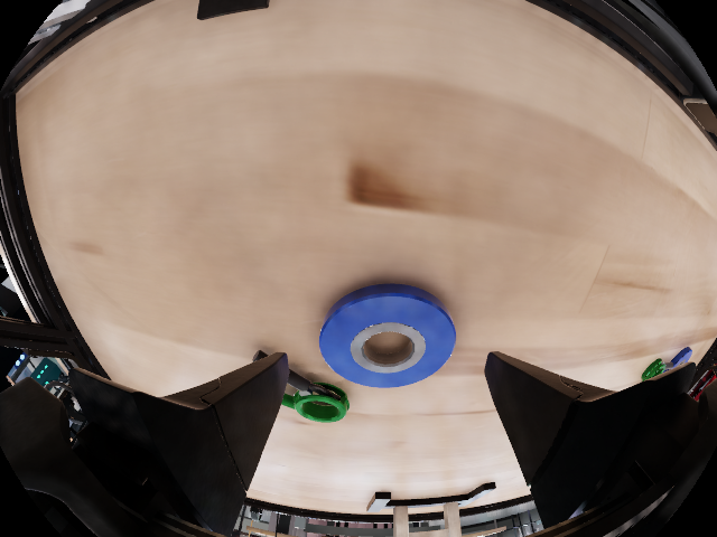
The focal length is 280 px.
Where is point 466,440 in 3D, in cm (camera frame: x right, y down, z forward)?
(9.5, 15.1, 19.7)

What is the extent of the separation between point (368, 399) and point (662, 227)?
215mm

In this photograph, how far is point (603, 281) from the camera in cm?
10.9

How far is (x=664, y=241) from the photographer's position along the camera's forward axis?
0.09 meters

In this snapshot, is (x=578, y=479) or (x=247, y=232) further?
(x=247, y=232)

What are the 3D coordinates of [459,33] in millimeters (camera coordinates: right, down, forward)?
(34, -78, 64)

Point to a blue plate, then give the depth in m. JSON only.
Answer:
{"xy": [427, 347], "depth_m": 0.121}

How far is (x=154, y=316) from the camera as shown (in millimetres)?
135

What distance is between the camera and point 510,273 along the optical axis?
110mm

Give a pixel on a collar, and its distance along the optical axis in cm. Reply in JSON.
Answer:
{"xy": [327, 416], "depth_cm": 15.7}

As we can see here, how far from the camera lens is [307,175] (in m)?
0.09

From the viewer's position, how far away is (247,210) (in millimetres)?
100

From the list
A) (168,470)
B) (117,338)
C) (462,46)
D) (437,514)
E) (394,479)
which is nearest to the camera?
(168,470)

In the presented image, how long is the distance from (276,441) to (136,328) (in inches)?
6.06

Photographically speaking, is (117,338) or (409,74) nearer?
(409,74)

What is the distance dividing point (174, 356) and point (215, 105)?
160 mm

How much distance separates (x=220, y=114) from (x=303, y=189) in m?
0.04

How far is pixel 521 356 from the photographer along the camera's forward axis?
13.8 centimetres

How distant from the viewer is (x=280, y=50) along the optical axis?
70 millimetres
